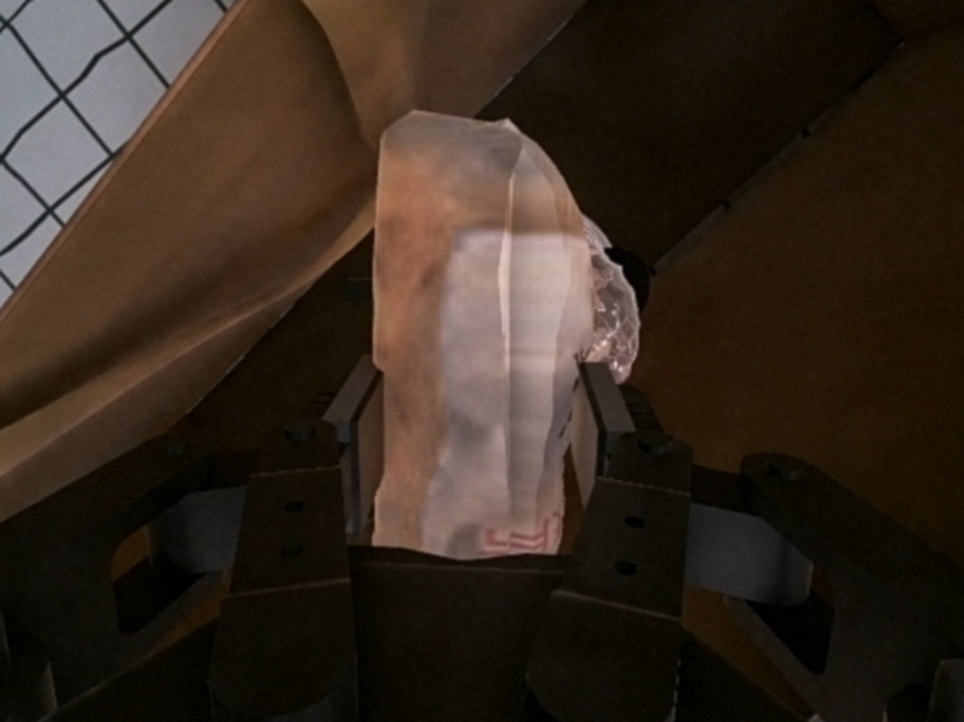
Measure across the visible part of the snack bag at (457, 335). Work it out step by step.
Physical size ≈ 4.8 cm
Endpoints: (373, 335), (592, 335)
Size in pixels = 592 - 373 = 219 px
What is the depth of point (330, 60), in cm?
12.4
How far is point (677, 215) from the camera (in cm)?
35.3
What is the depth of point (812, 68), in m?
0.33
